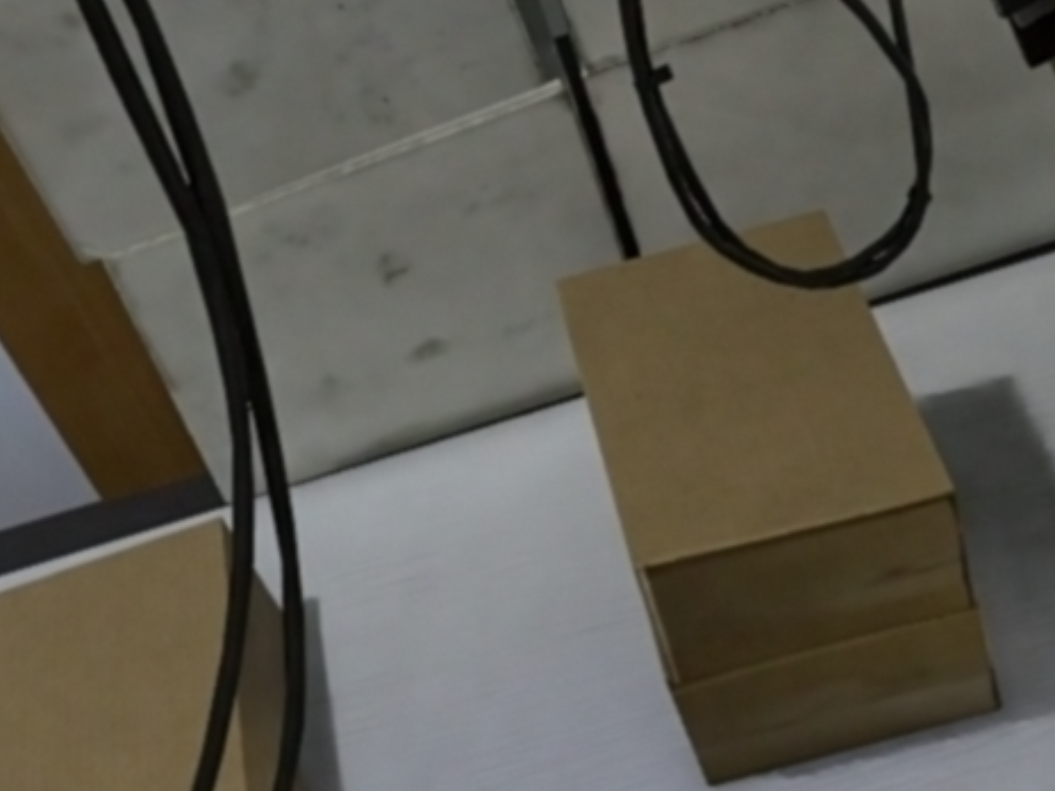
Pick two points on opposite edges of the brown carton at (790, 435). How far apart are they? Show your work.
Physical size ~ 14.3 cm
Opposite edges: (609, 486), (913, 402)
Apparent size = sqrt((913 - 609)**2 + (486 - 402)**2) = 315 px
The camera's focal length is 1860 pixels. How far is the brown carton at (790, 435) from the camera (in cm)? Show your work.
Distance from the camera = focal length * physical size / apparent size = 1860 * 14.3 / 315 = 84.4 cm
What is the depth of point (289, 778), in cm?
41.1
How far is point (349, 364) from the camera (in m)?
1.128
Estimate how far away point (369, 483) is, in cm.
117.1
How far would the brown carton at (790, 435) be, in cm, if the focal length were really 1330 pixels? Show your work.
Distance from the camera = focal length * physical size / apparent size = 1330 * 14.3 / 315 = 60.4 cm
